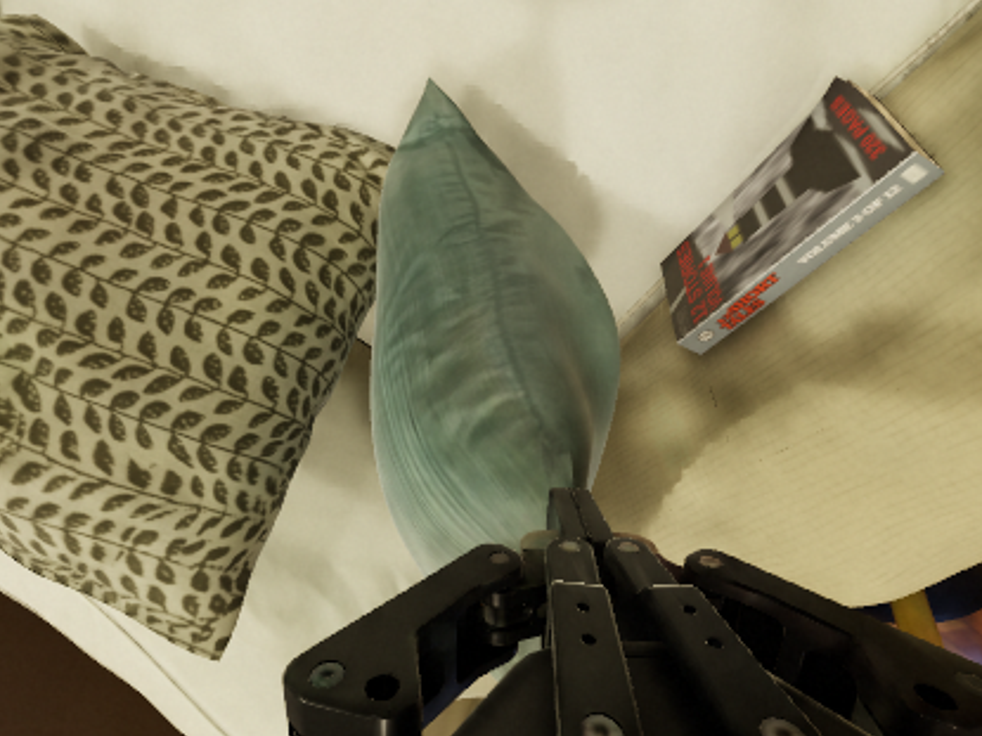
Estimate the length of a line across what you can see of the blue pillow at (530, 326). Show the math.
Physical size ≈ 16.5 cm
Opposite edges: (374, 326), (617, 326)
Apparent size = 617 - 374 = 243 px
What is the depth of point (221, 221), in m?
0.373
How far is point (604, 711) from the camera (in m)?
0.071
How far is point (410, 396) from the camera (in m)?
0.261
